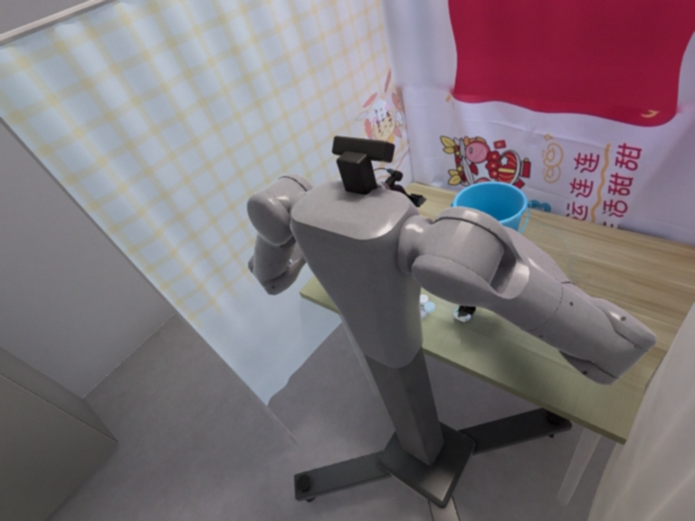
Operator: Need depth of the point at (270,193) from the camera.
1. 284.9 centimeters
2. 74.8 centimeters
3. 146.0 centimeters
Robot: 2.
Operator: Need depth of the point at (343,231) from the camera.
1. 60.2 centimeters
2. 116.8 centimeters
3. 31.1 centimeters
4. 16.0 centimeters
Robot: 1.
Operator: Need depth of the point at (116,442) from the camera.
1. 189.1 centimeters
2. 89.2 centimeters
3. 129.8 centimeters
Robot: 1.
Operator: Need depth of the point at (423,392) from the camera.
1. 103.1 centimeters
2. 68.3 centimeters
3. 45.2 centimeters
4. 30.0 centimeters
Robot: 1.
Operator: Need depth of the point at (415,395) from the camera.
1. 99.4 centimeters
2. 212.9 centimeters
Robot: 1.
